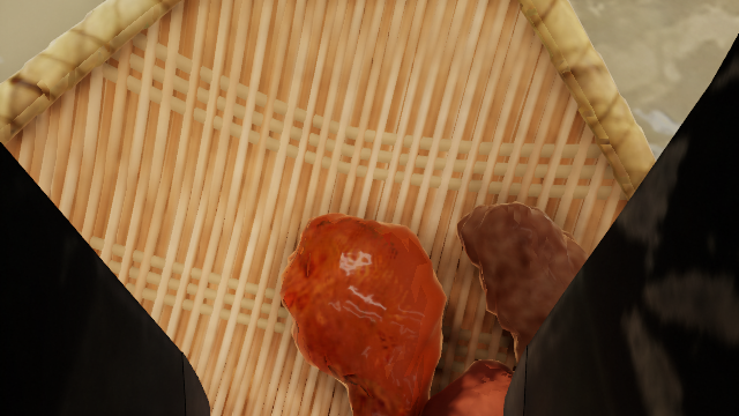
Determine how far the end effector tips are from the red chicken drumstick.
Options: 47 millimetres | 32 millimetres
32 millimetres
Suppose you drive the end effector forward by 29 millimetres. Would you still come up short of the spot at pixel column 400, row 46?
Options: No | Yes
Yes
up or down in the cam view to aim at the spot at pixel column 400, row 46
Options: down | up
up
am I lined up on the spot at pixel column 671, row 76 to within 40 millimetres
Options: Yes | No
No
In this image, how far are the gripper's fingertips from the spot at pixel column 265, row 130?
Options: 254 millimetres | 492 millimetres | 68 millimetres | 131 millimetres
68 millimetres
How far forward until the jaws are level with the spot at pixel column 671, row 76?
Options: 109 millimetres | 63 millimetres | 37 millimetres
109 millimetres
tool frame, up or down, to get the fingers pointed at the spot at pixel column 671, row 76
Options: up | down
up
